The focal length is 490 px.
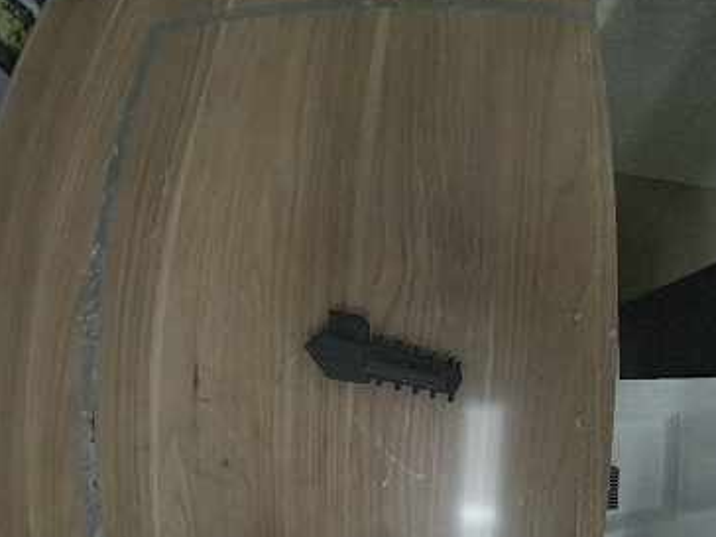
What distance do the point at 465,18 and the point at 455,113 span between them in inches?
4.55

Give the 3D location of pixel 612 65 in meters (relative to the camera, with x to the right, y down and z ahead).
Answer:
(0.462, -0.407, 0.799)

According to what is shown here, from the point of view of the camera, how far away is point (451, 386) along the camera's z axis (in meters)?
0.347

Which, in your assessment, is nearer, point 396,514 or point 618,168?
point 396,514

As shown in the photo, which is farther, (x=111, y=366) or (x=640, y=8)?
(x=640, y=8)

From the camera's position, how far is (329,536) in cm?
34.9

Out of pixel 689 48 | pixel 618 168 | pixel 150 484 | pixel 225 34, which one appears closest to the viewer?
pixel 150 484

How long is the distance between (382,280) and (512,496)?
7.83 inches

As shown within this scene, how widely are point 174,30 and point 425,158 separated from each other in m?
0.334

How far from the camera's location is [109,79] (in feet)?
1.619

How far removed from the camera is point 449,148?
406 millimetres

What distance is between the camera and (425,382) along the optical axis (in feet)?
1.129

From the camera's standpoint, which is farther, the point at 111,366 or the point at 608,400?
the point at 111,366

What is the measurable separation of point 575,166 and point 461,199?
0.344 ft

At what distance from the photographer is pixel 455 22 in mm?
438

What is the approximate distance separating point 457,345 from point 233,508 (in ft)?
0.754

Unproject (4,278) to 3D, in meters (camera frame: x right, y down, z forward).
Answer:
(-0.400, -0.007, 0.460)

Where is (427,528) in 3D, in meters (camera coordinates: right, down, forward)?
(0.050, 0.199, 0.339)

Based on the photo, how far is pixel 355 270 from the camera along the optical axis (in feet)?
1.293

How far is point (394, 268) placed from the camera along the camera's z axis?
1.278 feet

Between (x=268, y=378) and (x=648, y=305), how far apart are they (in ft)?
1.998

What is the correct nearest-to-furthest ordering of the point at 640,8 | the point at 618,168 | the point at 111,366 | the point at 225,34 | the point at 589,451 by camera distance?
1. the point at 589,451
2. the point at 111,366
3. the point at 225,34
4. the point at 640,8
5. the point at 618,168

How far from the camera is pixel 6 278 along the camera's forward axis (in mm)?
460
